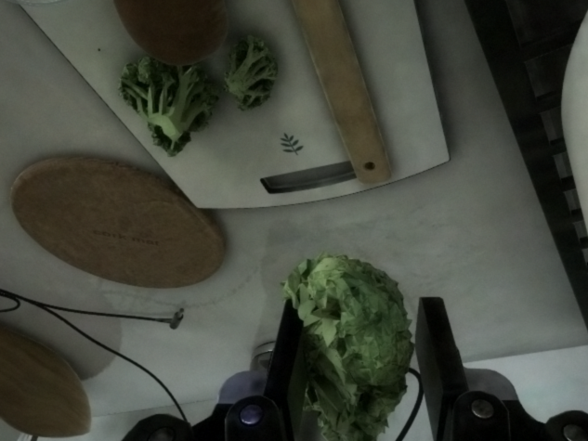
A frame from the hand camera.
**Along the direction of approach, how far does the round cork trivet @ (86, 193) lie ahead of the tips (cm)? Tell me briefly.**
Roughly 24.8 cm ahead of the tips.

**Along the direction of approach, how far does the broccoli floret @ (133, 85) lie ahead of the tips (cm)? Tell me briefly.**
Roughly 18.3 cm ahead of the tips.

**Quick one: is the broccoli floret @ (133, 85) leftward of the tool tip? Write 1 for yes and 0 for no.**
1

